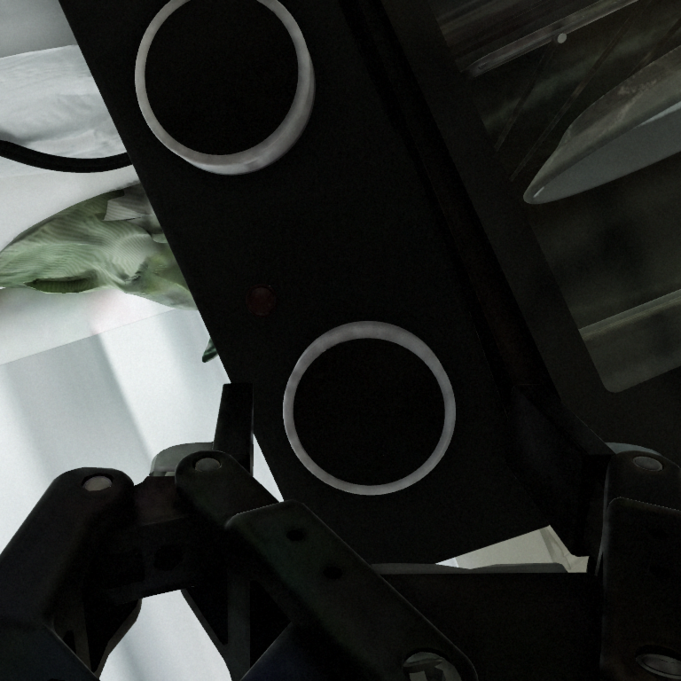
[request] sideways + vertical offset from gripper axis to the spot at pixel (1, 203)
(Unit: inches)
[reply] left: 6.4; up: 0.9
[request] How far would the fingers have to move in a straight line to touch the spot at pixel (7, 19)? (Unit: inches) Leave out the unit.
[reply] 6.7
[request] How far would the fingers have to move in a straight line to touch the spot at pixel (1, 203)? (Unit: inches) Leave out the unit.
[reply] 10.4
